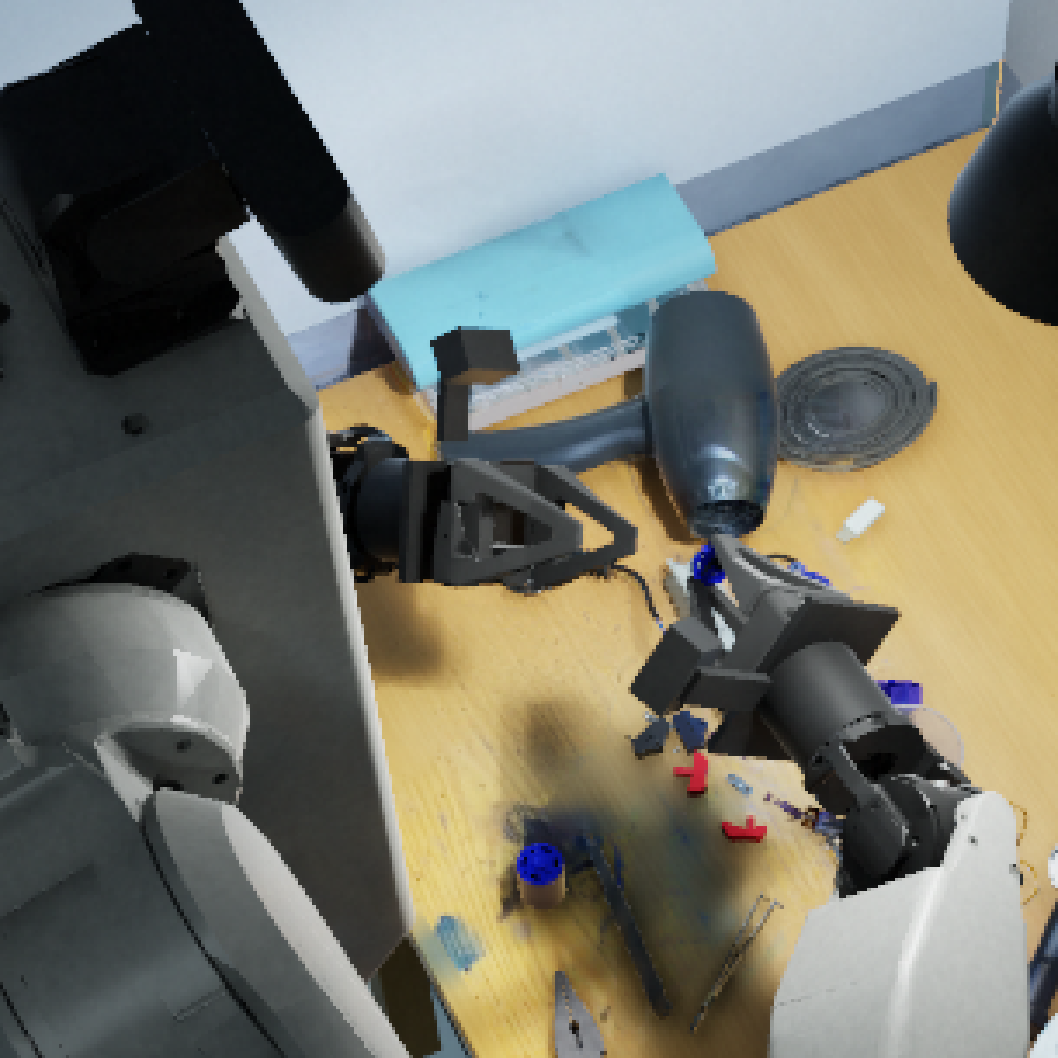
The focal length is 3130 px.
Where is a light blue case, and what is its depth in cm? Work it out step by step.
Position in the image: (636, 223)
Edge pixels: (388, 340), (693, 219)
Apparent size = sqrt((693 - 388)^2 + (340 - 219)^2) = 328 px
True size: about 21.3 cm
Depth = focal length * true size / apparent size = 3130 * 21.3 / 328 = 203.3 cm
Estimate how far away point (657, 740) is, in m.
1.860
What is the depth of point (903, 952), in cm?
142.6
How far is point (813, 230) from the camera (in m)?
2.065
